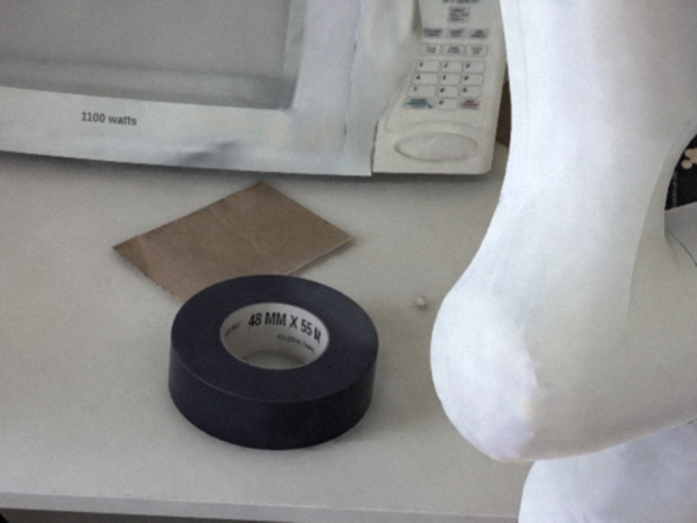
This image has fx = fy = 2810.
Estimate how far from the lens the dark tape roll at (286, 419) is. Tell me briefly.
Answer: About 2.02 meters.
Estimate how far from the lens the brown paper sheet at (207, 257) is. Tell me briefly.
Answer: About 2.22 meters.
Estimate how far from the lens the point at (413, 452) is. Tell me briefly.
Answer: About 2.05 meters.
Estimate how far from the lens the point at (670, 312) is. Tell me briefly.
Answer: About 1.40 meters.
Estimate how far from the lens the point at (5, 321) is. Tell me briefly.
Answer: About 2.13 meters.
